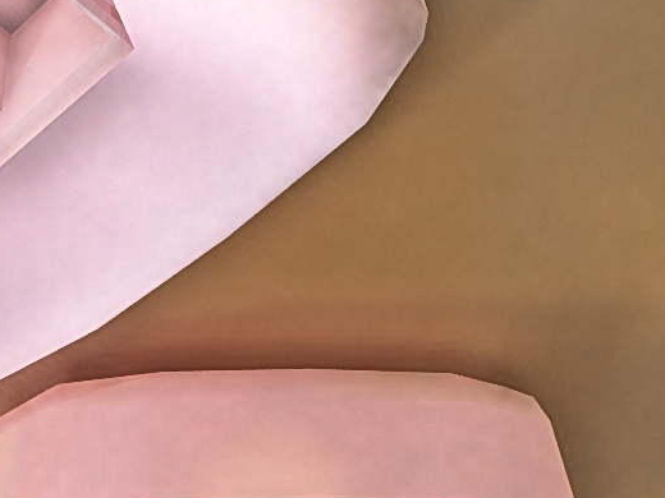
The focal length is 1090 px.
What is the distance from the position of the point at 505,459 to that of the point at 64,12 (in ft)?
0.160

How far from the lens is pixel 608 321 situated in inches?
4.09

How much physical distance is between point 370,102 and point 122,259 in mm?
19

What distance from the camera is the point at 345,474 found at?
0.085m

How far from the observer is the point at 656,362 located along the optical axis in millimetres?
108

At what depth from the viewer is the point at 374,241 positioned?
0.310 feet

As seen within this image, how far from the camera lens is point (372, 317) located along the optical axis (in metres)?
0.101

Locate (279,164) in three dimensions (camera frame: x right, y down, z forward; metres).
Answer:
(-0.003, -0.005, 0.067)

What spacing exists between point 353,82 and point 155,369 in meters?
0.048

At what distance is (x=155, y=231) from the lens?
0.068 metres

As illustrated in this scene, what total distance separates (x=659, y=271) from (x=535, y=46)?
0.028 metres

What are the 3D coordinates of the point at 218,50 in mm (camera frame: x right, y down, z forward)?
(-6, -11, 60)

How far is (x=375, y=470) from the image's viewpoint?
8.6 centimetres

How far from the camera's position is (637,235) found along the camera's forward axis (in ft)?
0.318

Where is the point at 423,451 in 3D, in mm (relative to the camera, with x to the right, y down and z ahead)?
(7, 16, 88)

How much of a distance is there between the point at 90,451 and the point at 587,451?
5.5cm

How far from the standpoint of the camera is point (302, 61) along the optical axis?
61 mm
